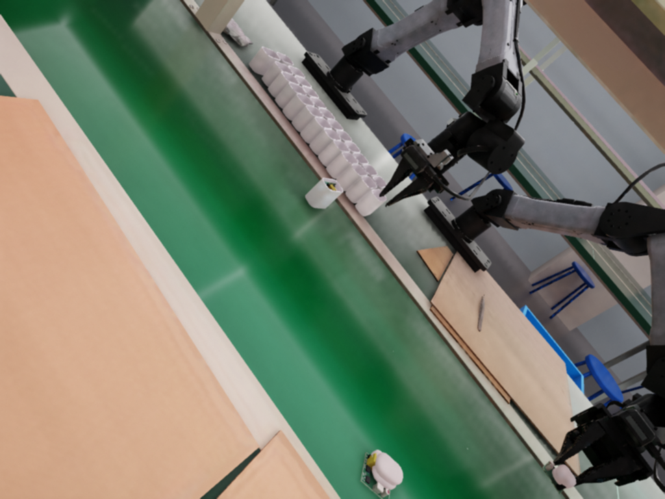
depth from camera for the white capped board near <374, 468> Around 490 millimetres.
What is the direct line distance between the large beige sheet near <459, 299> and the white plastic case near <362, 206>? Around 262 millimetres.
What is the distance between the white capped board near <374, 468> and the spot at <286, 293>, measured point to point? Around 213 millimetres.
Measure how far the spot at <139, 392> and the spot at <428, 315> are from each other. Around 535 millimetres.
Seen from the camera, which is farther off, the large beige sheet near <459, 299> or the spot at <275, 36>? The spot at <275, 36>.
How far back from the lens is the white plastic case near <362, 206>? Around 859 millimetres.
